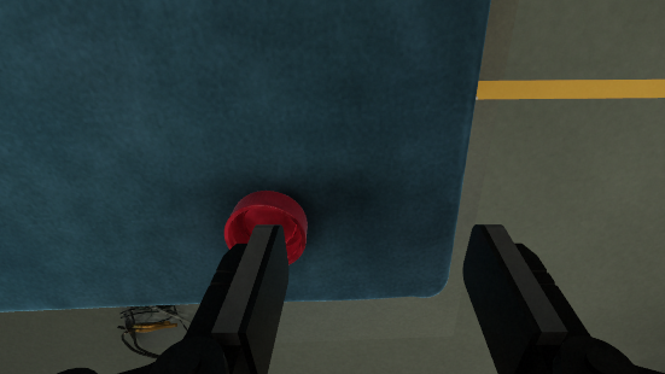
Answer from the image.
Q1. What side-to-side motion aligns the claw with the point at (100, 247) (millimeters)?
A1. Best guess: 120 mm to the left.

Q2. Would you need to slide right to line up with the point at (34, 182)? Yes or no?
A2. no

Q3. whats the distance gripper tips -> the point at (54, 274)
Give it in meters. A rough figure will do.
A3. Around 0.16 m to the point at (54, 274).

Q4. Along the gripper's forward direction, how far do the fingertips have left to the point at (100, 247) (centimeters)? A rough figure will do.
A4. 4 cm forward.

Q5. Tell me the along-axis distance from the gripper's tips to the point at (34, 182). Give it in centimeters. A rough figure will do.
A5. I'd say 4 cm.

